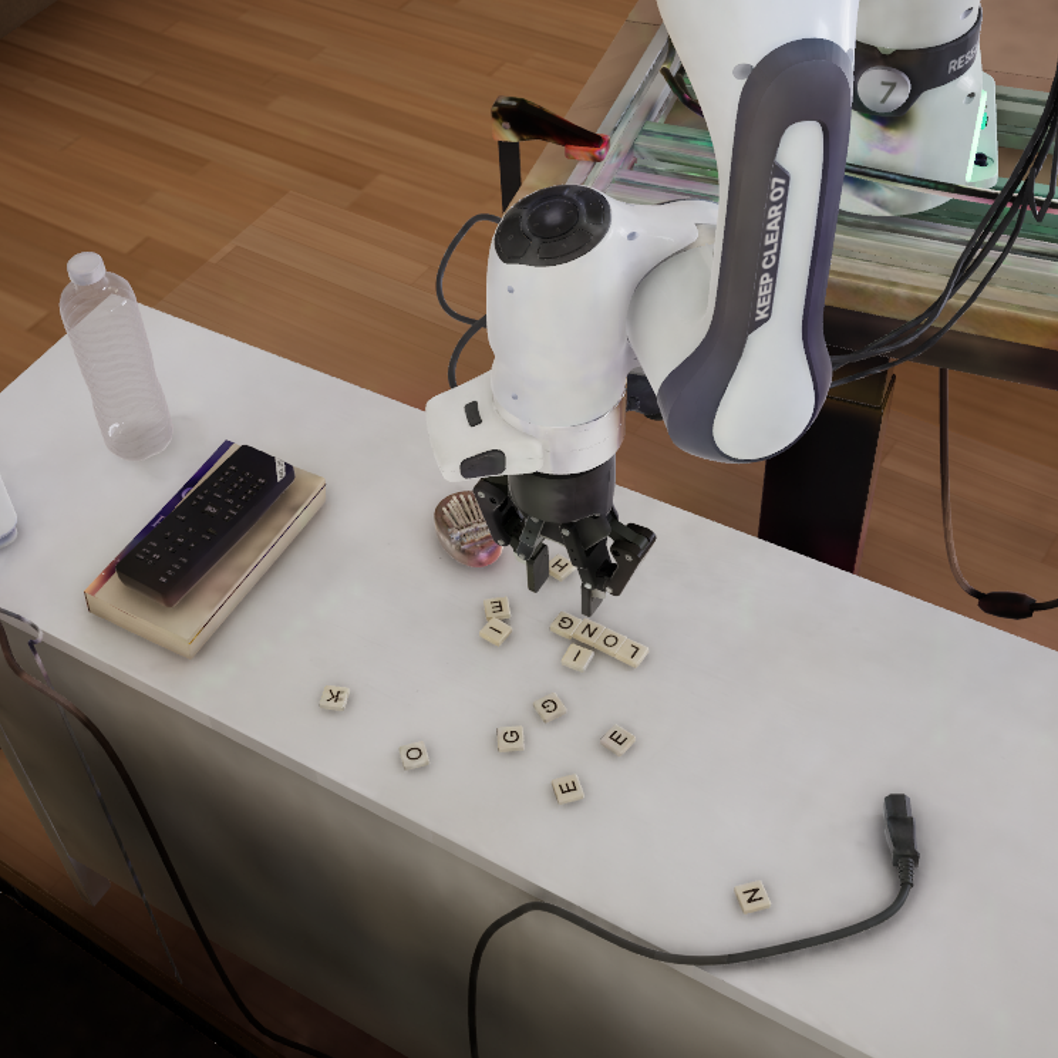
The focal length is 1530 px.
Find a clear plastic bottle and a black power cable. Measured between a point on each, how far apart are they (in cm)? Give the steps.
Clear plastic bottle: pixel (104, 342), depth ≈ 123.8 cm
Black power cable: pixel (903, 855), depth ≈ 100.4 cm
Difference in the image plane ≈ 68.2 cm
Depth difference = 123.8 - 100.4 = 23.4 cm
Total distance = sqrt(difference in the image plane^2 + depth difference^2) = sqrt(68.2^2 + 23.4^2) = 72.1 cm
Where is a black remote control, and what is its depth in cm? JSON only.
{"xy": [259, 478], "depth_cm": 124.2}
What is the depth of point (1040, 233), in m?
1.250
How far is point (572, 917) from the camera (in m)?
1.010
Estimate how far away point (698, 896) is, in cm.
101.9
